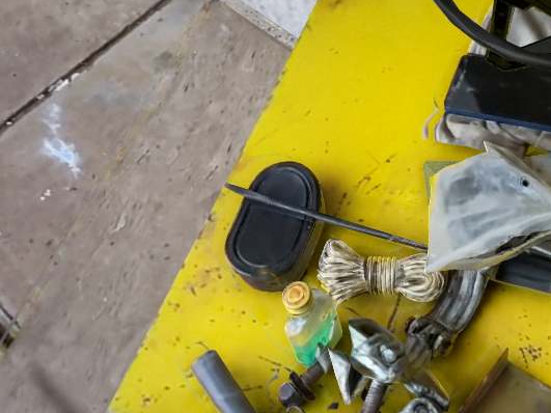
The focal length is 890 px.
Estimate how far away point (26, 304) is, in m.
1.400
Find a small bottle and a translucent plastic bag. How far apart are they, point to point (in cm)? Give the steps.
Small bottle: at (326, 330), depth ≈ 68.7 cm
Translucent plastic bag: at (500, 208), depth ≈ 65.8 cm
Gap in the image plane ≈ 16.1 cm
Depth gap = 68.7 − 65.8 = 2.9 cm
Total distance = √(gap in the image plane² + depth gap²) = √(16.1² + 2.9²) = 16.4 cm
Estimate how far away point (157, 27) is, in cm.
170.6
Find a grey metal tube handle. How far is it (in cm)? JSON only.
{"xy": [233, 412], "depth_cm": 67.2}
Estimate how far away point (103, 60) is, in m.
1.678
